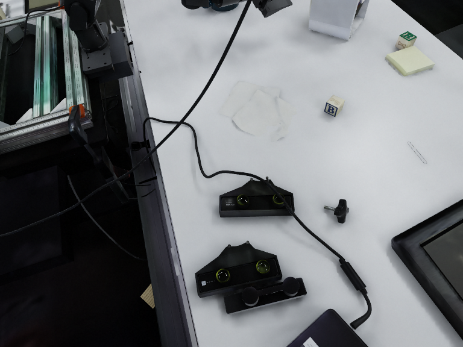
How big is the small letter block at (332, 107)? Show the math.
Real size ≈ 4.0 cm
Opposite edges: (329, 114), (338, 97)
Apparent size = √((338 - 329)² + (114 - 97)²) = 19 px
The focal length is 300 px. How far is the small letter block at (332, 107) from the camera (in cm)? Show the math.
Depth = focal length × real size / apparent size = 300 × 4.0 / 19 = 63.2 cm
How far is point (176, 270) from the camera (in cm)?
73.1
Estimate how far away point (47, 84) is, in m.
0.71
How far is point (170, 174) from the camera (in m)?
0.61
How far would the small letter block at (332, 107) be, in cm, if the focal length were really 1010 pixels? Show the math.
Depth = focal length × real size / apparent size = 1010 × 4.0 / 19 = 212.6 cm
